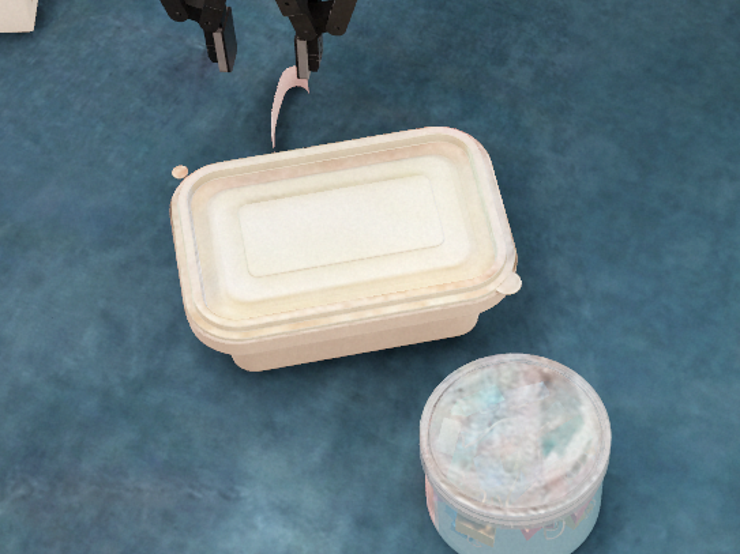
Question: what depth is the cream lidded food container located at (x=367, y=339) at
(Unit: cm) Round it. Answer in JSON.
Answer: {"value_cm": 111}

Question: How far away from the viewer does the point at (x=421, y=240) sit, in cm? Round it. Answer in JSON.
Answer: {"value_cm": 109}

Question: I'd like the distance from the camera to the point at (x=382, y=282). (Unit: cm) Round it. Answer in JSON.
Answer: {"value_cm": 108}

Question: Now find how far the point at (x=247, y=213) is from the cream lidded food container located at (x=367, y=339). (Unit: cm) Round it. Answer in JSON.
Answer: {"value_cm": 10}

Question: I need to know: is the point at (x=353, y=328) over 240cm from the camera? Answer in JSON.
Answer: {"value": false}

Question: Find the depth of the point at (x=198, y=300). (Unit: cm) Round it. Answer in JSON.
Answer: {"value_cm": 107}

